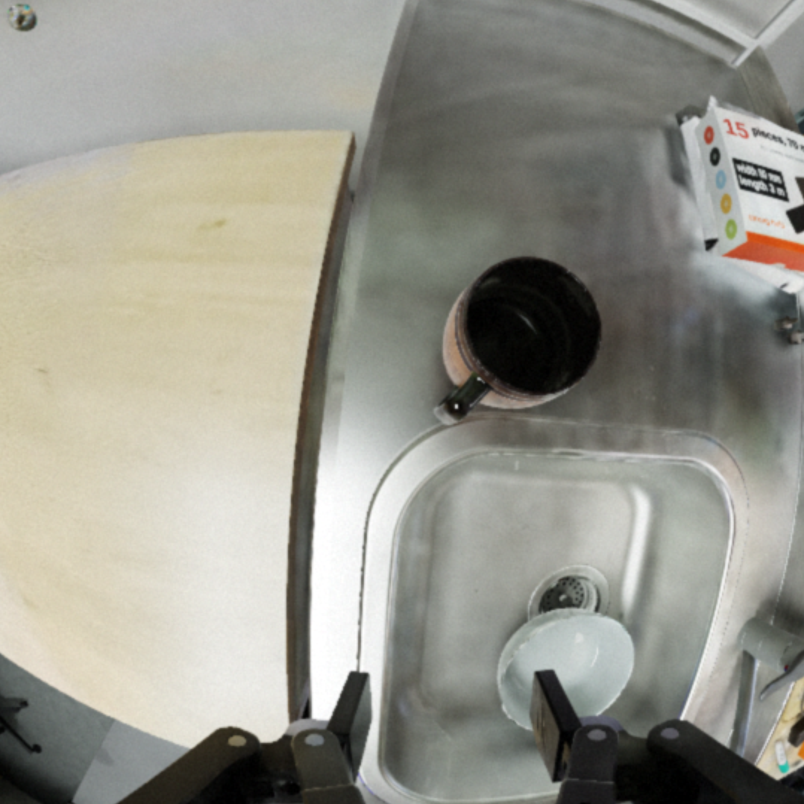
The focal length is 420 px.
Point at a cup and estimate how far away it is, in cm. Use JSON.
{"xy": [519, 306], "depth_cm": 33.1}
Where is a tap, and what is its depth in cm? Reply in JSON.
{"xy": [770, 643], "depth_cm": 29.7}
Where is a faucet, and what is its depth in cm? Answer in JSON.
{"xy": [749, 688], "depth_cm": 29.5}
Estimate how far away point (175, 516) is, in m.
0.301
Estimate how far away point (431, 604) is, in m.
0.463
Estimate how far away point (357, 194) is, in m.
0.339
